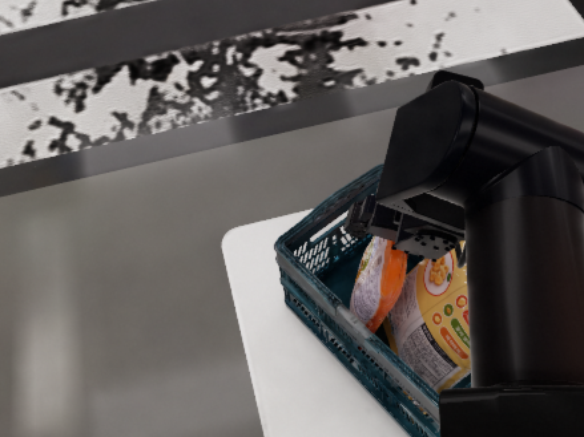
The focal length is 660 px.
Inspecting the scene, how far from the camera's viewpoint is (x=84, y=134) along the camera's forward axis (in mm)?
2247

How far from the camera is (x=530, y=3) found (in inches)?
96.92

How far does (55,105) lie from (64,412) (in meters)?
1.160

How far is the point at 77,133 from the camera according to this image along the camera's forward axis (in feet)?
7.393

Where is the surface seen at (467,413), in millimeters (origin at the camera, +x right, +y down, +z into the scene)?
(83, 93, 319)

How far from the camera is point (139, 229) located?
2.000m

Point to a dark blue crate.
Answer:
(333, 288)

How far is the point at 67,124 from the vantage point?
7.492ft

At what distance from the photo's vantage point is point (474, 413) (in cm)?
31.8

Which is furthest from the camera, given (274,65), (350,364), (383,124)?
(274,65)

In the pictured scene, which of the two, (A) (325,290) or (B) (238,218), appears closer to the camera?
(A) (325,290)

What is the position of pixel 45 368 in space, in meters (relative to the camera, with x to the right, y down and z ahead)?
(-0.668, 0.408, 1.750)

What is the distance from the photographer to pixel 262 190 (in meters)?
2.053

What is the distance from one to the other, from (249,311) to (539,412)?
68.9 centimetres

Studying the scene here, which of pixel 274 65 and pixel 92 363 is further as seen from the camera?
pixel 274 65

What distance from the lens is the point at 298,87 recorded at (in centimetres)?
230.4

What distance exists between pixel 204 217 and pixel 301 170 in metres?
0.340

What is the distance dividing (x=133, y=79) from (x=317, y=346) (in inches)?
67.95
